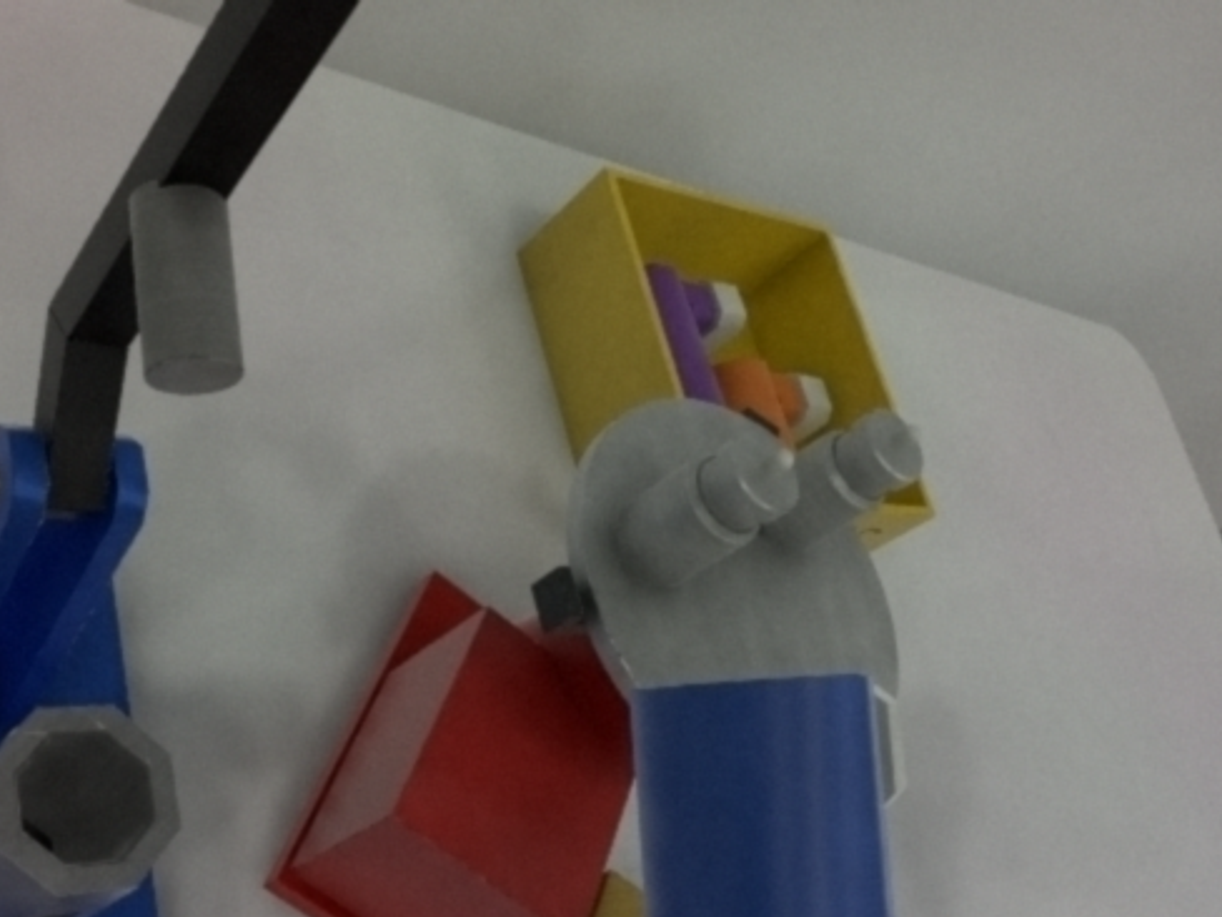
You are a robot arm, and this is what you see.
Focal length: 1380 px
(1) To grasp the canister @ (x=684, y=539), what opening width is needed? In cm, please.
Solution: 2.2
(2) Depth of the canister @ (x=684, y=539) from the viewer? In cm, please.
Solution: 30.0
